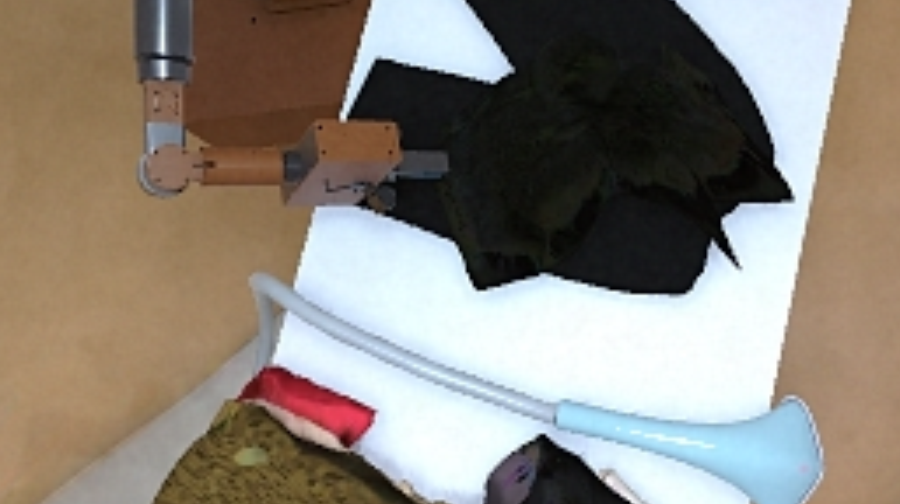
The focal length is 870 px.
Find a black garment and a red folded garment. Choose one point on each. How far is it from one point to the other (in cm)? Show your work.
Black garment: pixel (586, 120), depth: about 104.4 cm
Red folded garment: pixel (292, 390), depth: about 104.4 cm
Difference across the image: about 48.0 cm
Depth difference = 104.4 - 104.4 = 0.0 cm
Total distance = sqrt(difference across the image^2 + depth difference^2) = sqrt(48.0^2 + 0.0^2) = 48.0 cm
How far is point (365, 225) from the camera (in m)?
1.101
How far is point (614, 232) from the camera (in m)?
1.055
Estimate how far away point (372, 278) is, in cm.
108.9
